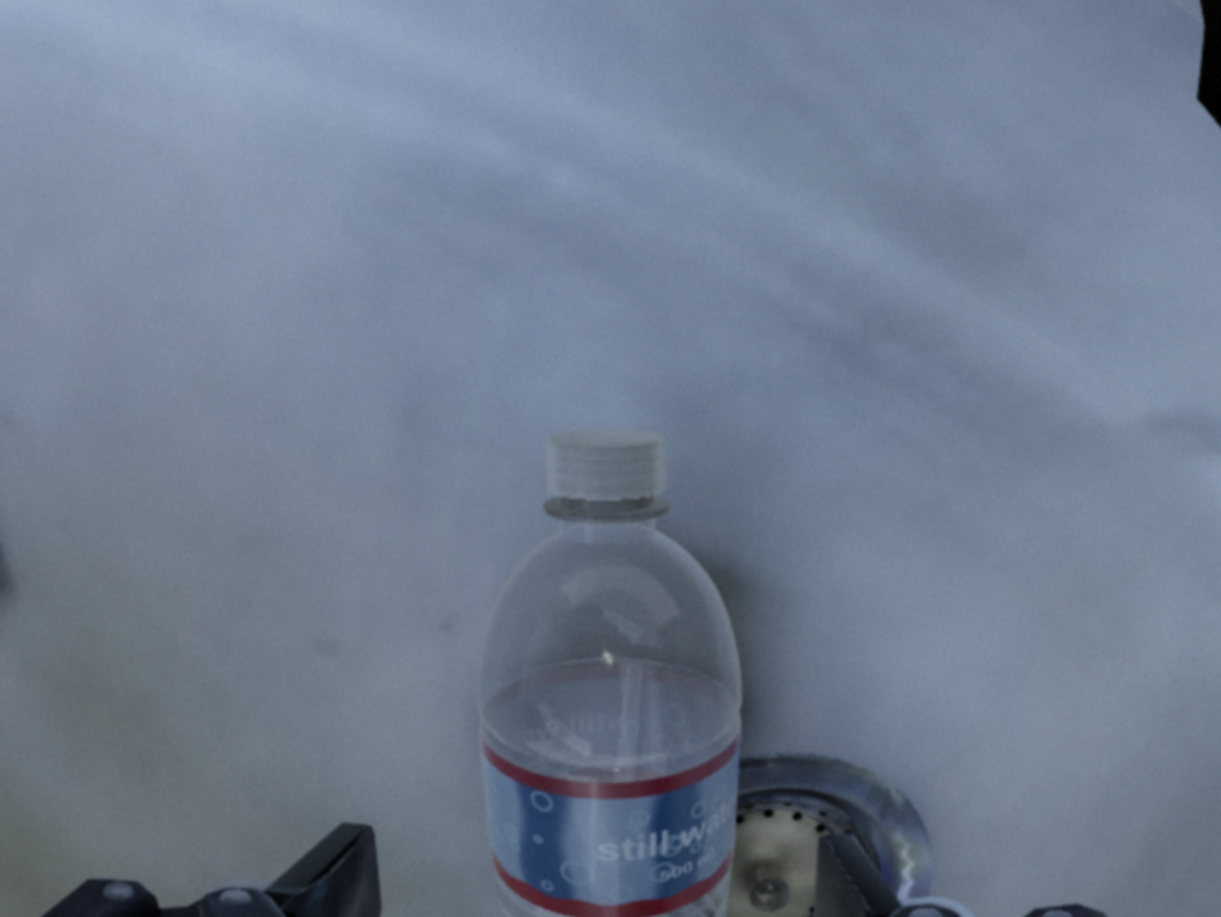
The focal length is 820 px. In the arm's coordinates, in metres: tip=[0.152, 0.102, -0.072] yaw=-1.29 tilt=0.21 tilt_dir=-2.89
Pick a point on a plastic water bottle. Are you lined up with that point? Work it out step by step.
Plastic water bottle: at (650, 685)
Spot straight below the gripper: (603, 821)
Gap right in the picture ≈ 0.011 m
Gap up in the picture ≈ 0.031 m
Picture right, in the arm's axes = (cos(yaw), sin(yaw)) = (cos(-1.29), sin(-1.29)) = (0.277, -0.961)
Picture up, in the arm's axes = (-sin(yaw), cos(yaw)) = (0.961, 0.277)
Move = gap right · picture right + gap up · picture up = 0.011 · (0.277, -0.961) + 0.031 · (0.961, 0.277) = (0.033, -0.002) m
New position = tip + move = (0.152, 0.102) + (0.033, -0.002) = (0.185, 0.100) m
Distance to move = √(0.033² + (-0.002)²) = 0.033 m
Lined up (within 0.02 m)? 0.033 ≥ 0.02, so no
